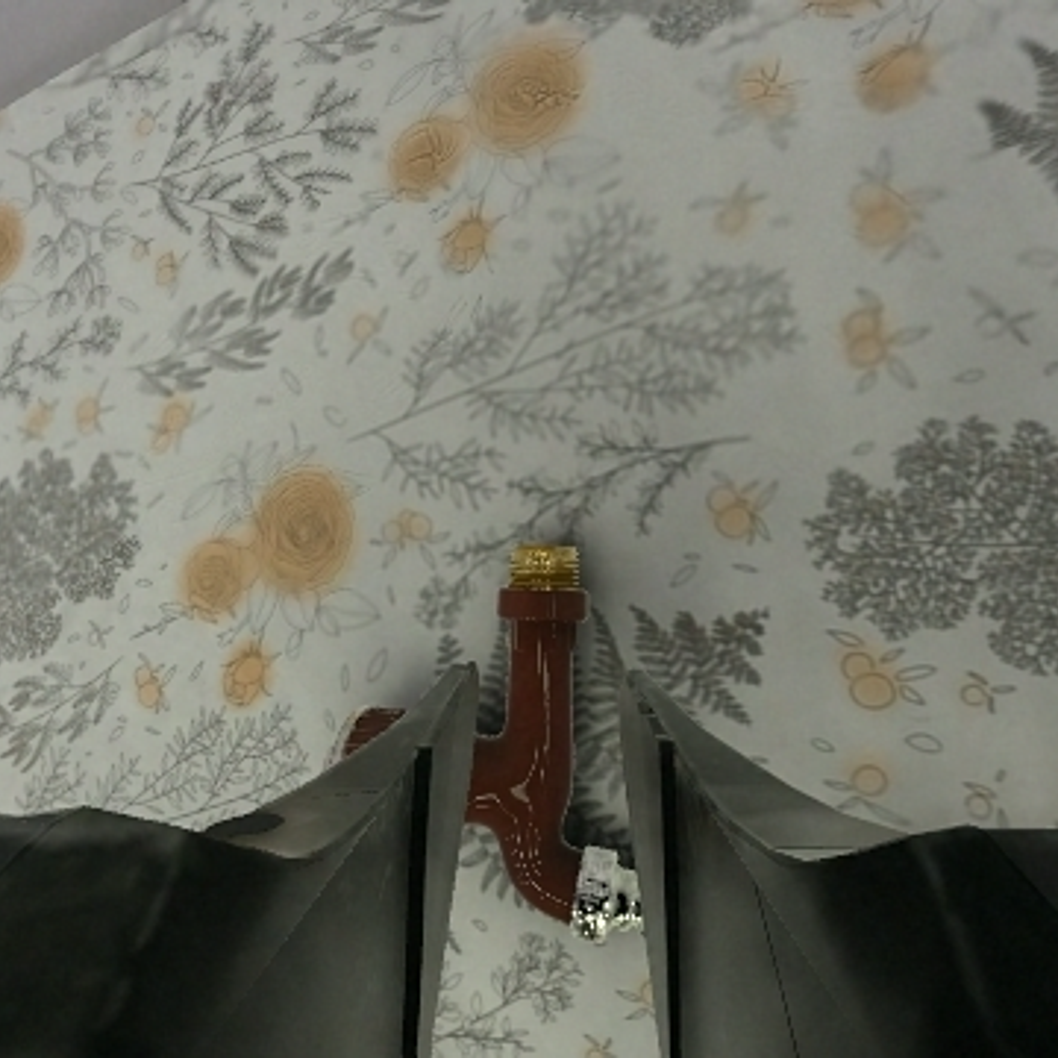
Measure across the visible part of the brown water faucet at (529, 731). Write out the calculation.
Physical span ~ 9.3 cm
Edge pixels: (505, 588), (563, 922)
Apparent span = sqrt((563 - 505)**2 + (922 - 588)**2) = 339 px
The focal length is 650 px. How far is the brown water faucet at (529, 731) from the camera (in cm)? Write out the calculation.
Depth = focal length * physical span / apparent span = 650 * 9.3 / 339 = 17.8 cm
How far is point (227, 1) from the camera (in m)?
0.27
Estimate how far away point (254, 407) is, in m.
0.25
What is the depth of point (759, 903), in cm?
6.4
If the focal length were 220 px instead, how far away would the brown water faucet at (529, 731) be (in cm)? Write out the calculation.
Depth = focal length * physical span / apparent span = 220 * 9.3 / 339 = 6.0 cm
